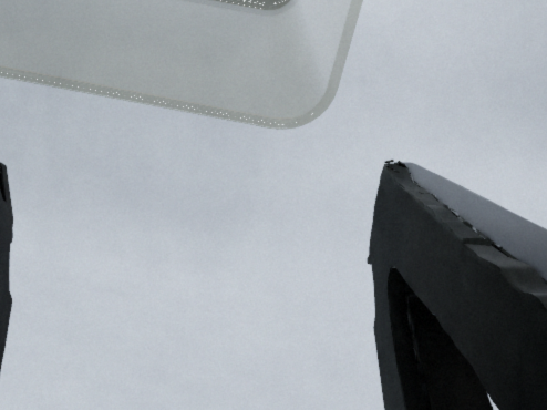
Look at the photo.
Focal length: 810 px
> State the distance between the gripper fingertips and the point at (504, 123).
18.9 cm
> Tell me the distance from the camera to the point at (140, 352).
31.6 cm
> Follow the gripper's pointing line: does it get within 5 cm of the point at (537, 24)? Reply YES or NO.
NO
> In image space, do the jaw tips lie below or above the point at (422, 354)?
above
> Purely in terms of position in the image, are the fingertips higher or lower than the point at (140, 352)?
higher
